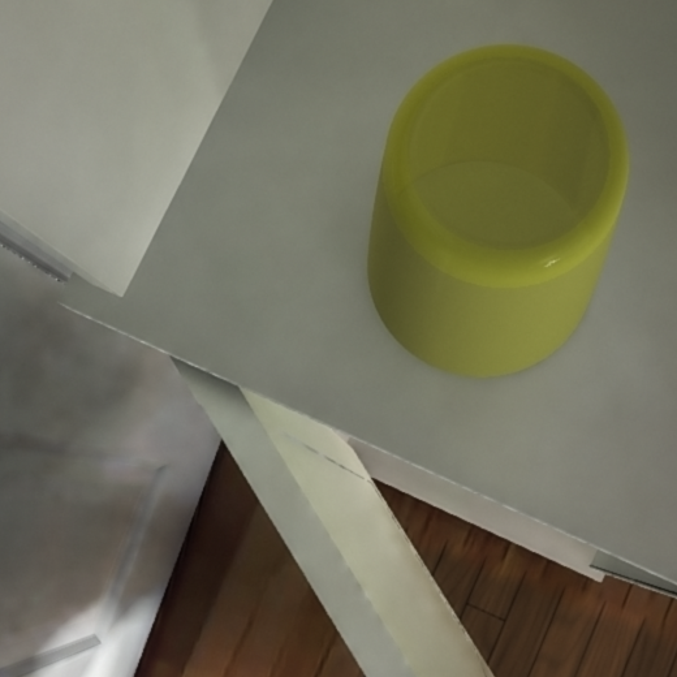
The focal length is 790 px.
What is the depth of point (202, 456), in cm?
102.7
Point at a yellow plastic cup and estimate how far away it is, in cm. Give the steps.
Position in the image: (494, 155)
Edges: (377, 181), (610, 239)
Size in pixels = √((610 - 377)² + (239 - 181)²) = 240 px
Actual size ≈ 5.7 cm
Depth = focal length × actual size / size in pixels = 790 × 5.7 / 240 = 18.8 cm
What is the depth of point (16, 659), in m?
0.714
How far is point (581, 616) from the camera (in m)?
1.063
